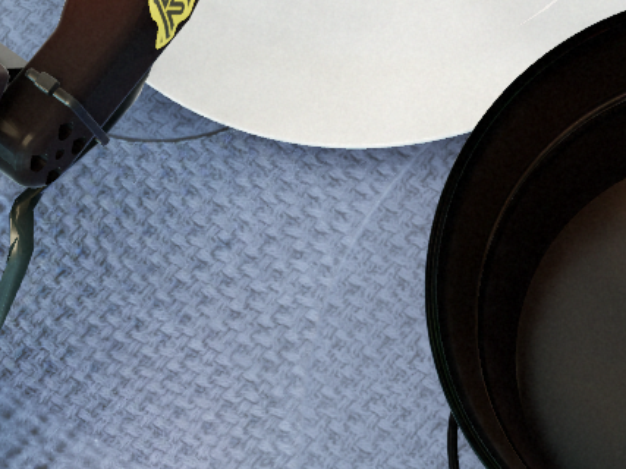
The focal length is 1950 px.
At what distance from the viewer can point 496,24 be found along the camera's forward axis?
64.8 centimetres

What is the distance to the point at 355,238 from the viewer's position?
2.084 ft

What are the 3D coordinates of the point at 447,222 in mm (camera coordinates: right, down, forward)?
(38, -3, 543)

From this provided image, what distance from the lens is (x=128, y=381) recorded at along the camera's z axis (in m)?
0.634

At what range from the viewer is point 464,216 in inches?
21.72

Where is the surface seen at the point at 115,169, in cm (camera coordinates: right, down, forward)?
(-6.6, -2.2, 65.9)

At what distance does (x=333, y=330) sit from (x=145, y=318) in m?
0.063

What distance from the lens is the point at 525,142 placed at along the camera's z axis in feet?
1.865

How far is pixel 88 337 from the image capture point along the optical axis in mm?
641

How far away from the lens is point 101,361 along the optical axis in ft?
2.093

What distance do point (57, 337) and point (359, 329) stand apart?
0.100 m

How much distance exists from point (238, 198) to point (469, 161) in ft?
0.400

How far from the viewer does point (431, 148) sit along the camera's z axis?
0.640 meters

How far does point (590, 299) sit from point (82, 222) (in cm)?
17.2

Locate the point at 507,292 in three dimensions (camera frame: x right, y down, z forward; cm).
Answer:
(6.0, 1.8, 60.0)

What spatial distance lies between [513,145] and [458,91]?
0.074m

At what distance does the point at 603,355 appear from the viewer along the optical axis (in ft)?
1.987

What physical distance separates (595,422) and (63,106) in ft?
0.703
